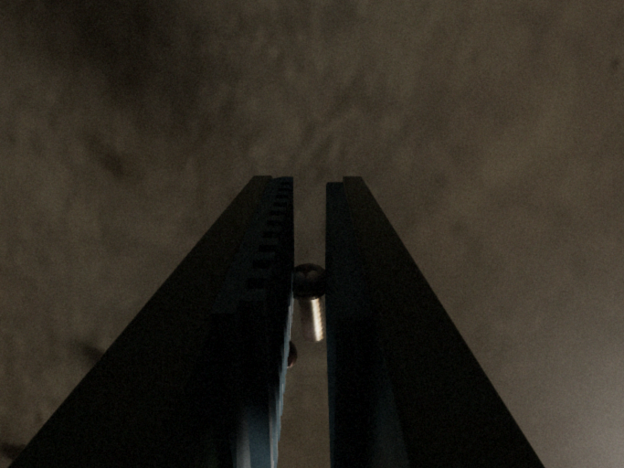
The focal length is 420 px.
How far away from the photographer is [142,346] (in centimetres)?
2.9

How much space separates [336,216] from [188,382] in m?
0.034

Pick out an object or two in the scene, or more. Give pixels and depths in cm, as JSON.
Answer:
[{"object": "screw", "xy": [304, 282], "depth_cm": 7.5}]

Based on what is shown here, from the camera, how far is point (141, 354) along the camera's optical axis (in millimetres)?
28

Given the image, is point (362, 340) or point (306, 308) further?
point (306, 308)

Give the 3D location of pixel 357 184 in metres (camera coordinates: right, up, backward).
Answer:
(0.008, 0.008, -0.071)

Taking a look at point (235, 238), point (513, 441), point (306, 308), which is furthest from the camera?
point (306, 308)

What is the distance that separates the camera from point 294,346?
119 millimetres

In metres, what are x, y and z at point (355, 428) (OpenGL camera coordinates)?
(0.004, -0.017, -0.038)

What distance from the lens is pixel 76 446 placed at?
22 millimetres

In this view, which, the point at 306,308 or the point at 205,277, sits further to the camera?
the point at 306,308

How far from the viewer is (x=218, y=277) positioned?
39 millimetres

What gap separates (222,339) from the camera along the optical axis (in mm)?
33

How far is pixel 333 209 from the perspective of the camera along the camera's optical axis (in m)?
0.060

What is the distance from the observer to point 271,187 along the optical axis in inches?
2.71
